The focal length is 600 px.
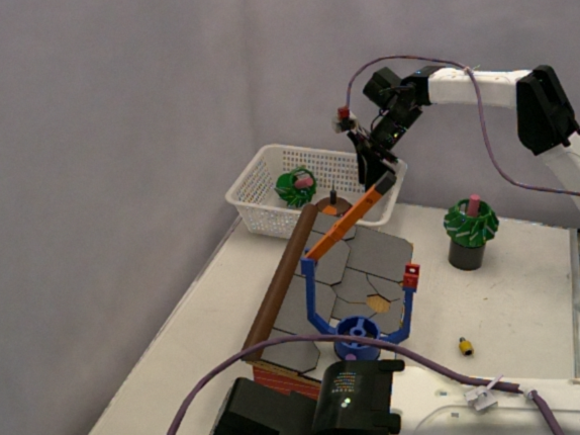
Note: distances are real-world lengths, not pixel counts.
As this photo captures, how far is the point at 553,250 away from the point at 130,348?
865 mm

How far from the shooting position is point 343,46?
131.7 cm

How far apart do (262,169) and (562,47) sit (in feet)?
2.251

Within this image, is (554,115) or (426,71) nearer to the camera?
(554,115)

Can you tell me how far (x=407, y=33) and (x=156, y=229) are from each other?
0.653m

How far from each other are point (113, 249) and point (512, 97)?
2.362 feet

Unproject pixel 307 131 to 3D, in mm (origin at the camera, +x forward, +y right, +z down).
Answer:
(1465, 43, -210)

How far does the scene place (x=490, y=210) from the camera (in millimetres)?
1154

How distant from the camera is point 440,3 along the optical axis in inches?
47.31

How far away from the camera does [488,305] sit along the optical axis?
3.709 ft

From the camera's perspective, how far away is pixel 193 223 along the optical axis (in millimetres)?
1272

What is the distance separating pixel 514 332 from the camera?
3.517ft

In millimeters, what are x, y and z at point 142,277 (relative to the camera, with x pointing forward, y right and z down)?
(1107, -268, 109)

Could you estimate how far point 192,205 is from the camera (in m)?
1.255

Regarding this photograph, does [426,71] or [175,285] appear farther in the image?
[175,285]

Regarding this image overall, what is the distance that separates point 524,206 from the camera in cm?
138.9

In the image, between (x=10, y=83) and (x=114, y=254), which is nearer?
(x=10, y=83)
